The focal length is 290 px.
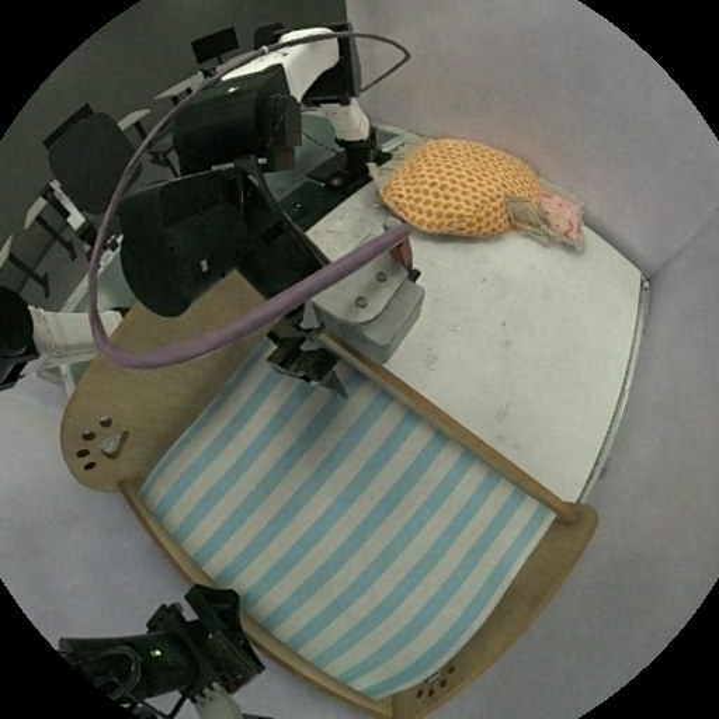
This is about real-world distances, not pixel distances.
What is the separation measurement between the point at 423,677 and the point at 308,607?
0.540 ft

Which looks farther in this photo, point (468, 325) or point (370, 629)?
point (468, 325)

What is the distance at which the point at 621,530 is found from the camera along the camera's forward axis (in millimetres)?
235

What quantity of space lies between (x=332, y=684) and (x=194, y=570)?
222mm

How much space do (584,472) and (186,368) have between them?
61.3 cm

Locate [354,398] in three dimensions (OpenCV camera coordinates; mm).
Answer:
(-6, 45, 334)

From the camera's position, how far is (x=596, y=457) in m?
0.365

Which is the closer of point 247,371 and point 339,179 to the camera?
point 247,371

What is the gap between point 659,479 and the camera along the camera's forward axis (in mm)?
221

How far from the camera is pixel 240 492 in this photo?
302mm

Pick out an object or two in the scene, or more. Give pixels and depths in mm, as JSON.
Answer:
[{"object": "pink pillow", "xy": [558, 207], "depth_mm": 495}]

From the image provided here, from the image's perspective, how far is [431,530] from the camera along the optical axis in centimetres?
27.6

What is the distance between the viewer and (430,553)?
10.37 inches

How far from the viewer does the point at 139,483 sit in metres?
0.305

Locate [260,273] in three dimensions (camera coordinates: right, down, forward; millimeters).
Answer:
(-67, -59, 184)

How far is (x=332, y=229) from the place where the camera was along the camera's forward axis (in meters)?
0.552

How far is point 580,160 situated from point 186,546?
1.046 metres
